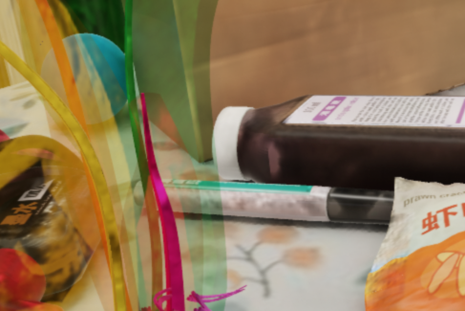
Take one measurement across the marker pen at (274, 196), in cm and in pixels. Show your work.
Real span ≈ 1.6 cm
Endpoints: (274, 217), (275, 183)
Apparent span = sqrt((275 - 274)^2 + (217 - 183)^2) = 34 px
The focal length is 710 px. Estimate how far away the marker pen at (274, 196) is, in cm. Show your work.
Depth = focal length * real span / apparent span = 710 * 1.6 / 34 = 33.4 cm
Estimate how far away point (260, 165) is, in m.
0.348
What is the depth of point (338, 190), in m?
0.322
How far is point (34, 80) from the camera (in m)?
0.127
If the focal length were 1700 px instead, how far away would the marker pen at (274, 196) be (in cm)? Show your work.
Depth = focal length * real span / apparent span = 1700 * 1.6 / 34 = 80.0 cm
